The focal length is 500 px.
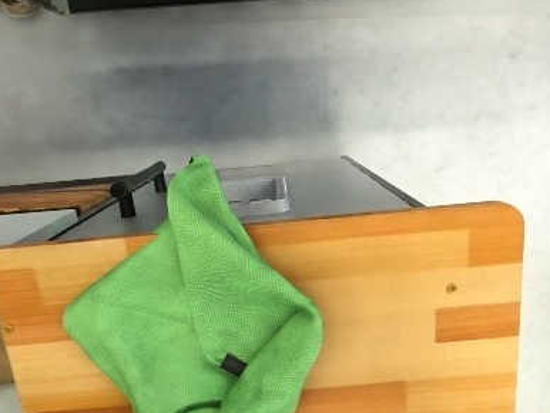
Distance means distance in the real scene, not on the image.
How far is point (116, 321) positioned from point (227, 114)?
23.54 inches

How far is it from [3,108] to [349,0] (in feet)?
2.045

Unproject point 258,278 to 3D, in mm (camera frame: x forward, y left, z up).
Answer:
(339, 11, -50)

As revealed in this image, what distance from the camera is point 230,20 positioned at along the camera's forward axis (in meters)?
0.882

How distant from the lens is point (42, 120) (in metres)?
0.910

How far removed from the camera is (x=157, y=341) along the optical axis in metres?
0.372

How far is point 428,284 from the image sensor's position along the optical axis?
37.1 centimetres

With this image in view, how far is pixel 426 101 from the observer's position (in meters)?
0.908

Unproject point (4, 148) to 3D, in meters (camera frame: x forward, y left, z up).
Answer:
(0.919, 0.480, 0.099)

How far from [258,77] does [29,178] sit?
45.3 cm

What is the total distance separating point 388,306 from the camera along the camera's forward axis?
1.228 feet

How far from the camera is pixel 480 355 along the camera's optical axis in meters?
0.382

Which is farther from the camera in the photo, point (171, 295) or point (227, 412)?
point (171, 295)

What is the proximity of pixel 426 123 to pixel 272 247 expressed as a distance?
2.096 feet

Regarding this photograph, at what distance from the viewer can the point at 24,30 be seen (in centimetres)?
88.3

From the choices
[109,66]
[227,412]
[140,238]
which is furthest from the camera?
[109,66]

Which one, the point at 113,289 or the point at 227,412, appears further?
the point at 113,289

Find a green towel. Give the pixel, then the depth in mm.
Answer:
(143, 323), 372 mm
